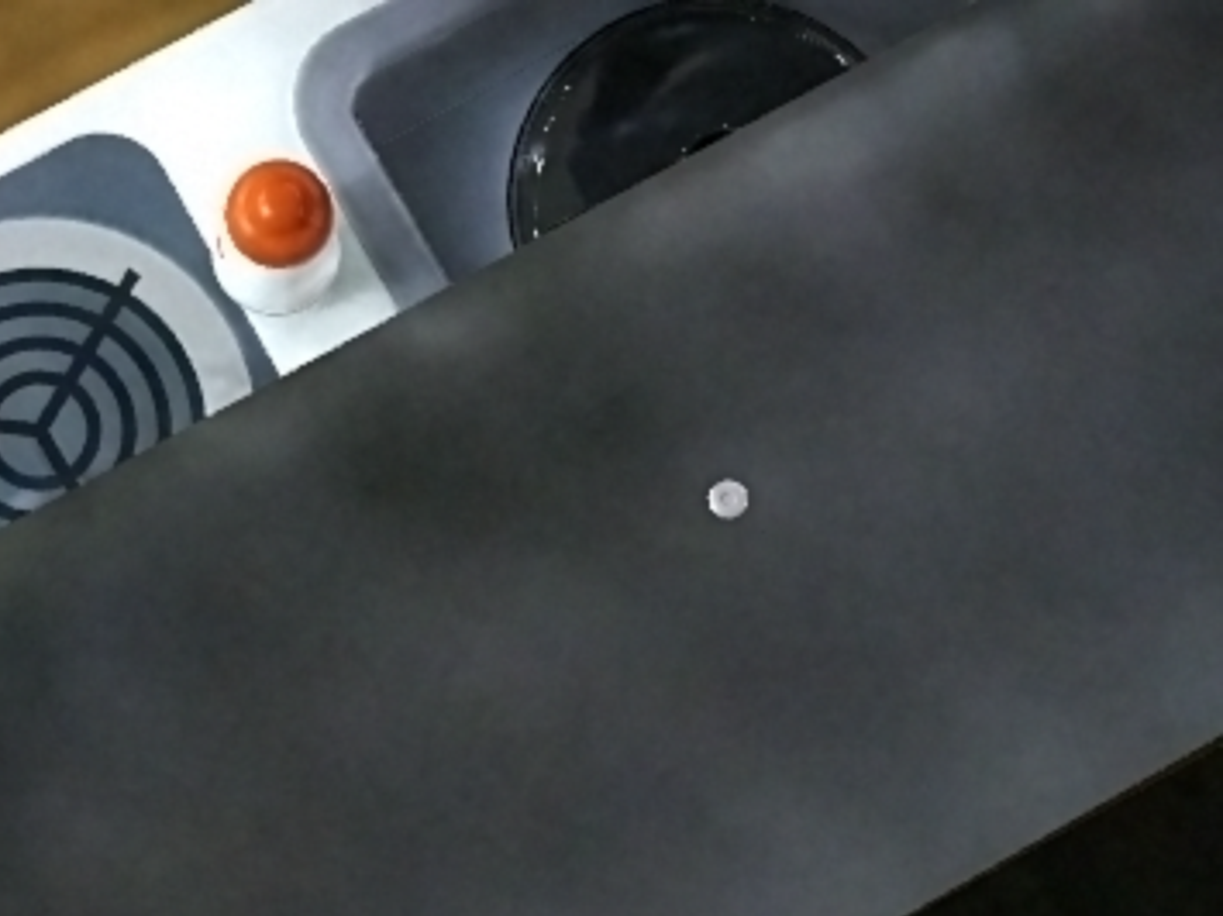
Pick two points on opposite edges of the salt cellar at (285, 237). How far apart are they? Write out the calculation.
Real span ≈ 3.4 cm
Edge pixels: (214, 237), (337, 237)
Span in pixels = 337 - 214 = 123 px
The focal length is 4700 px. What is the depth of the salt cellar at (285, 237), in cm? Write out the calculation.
Depth = focal length × real span / span in pixels = 4700 × 3.4 / 123 = 129.9 cm
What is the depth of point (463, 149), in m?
1.366
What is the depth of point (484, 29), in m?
1.311
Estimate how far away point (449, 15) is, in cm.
129.6
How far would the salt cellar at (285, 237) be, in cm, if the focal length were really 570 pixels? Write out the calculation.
Depth = focal length × real span / span in pixels = 570 × 3.4 / 123 = 15.8 cm
